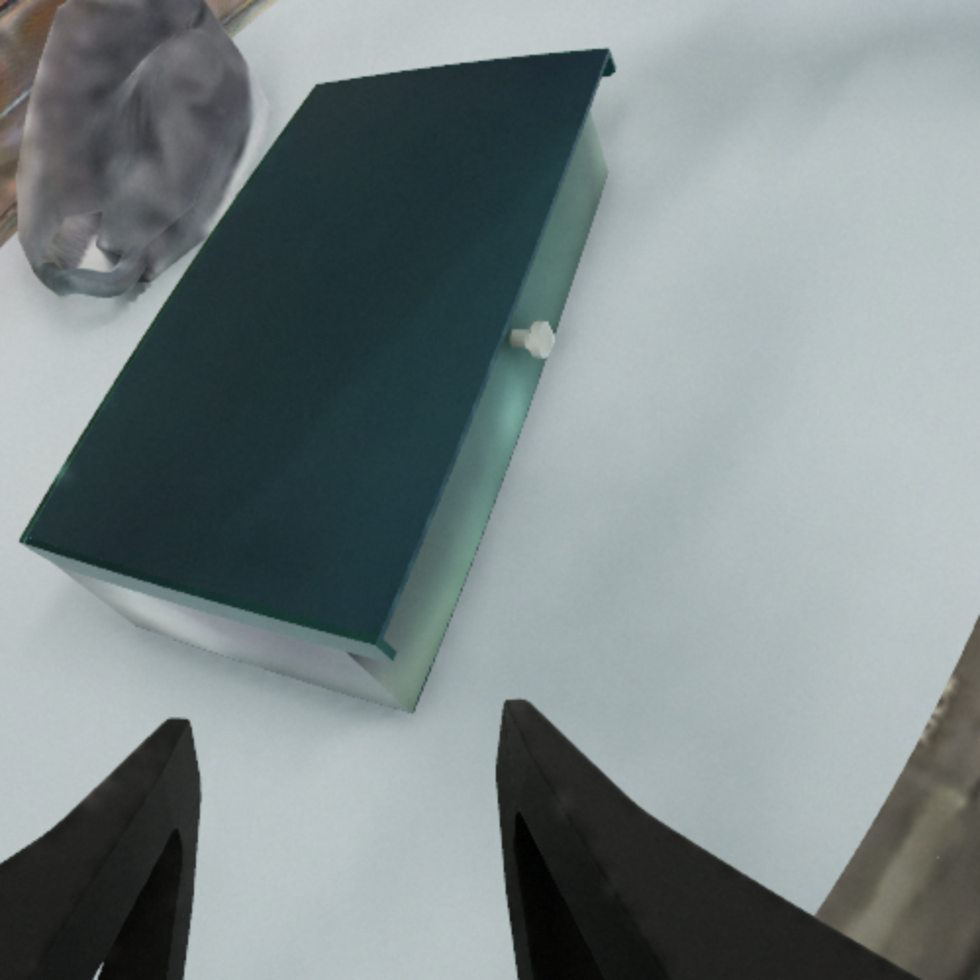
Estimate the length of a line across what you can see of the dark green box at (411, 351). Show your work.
Physical span ≈ 13.6 cm
Edges: (188, 268), (532, 397)
Apparent span = sqrt((532 - 188)^2 + (397 - 268)^2) = 367 px
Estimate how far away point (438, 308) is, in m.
0.254
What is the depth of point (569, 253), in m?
0.321
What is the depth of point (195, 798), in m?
0.108
